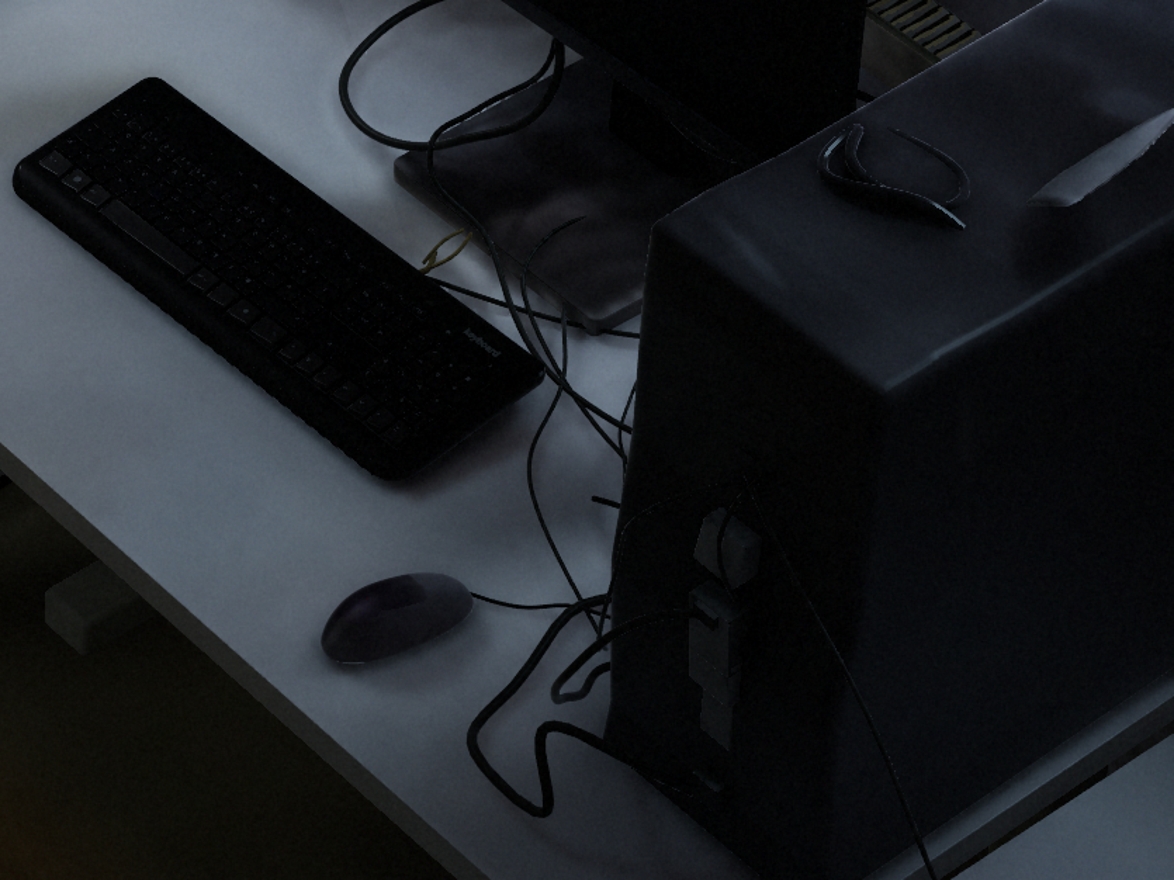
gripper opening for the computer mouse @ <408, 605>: 0.05m
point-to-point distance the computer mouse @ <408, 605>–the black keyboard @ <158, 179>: 0.51m
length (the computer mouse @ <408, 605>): 0.12m
